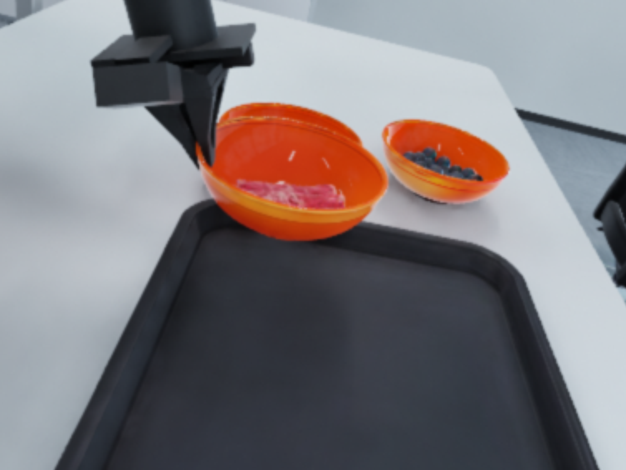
Q1. What's the length of the vector from the point at <92, 47> to the point at <382, 386>, in m? A rough figure will do.
A1. 0.68m

Q2. What's the length of the vector from the point at <234, 430> to the point at <399, 313>, in m? A rough figure will do.
A2. 0.18m

Q3. What's the length of the vector from the point at <465, 422> to the point at <251, 306>, in m? A rough figure will do.
A3. 0.18m

Q4. At what distance from the camera does the point at <251, 306> appear, in m? A rough figure will do.
A4. 0.48m

Q5. Guess how far the point at <92, 47> is from the lens. Answer in m. A rough figure will do.
A5. 0.87m

Q6. Depth check: which is nearer the camera, the point at <332, 246> or the point at <465, 422>?
A6. The point at <465, 422>

Q7. does the point at <382, 386> sit further than 1m away from the lens
True or false?
A7. False

Q8. For this image, determine the depth of the point at <399, 313>. Answer in m. A rough figure will do.
A8. 0.51m

